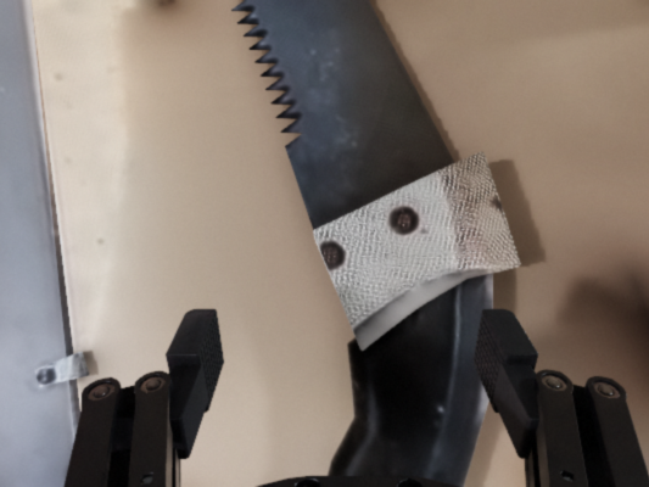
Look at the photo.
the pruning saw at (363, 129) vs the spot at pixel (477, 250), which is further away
pruning saw at (363, 129)
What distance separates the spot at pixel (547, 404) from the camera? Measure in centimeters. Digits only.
9.1
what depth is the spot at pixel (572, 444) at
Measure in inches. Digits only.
3.3
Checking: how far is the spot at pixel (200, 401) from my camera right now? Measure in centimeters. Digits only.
10.7
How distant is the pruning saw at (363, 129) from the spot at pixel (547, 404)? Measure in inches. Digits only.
5.2
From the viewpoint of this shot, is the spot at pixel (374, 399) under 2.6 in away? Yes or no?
no
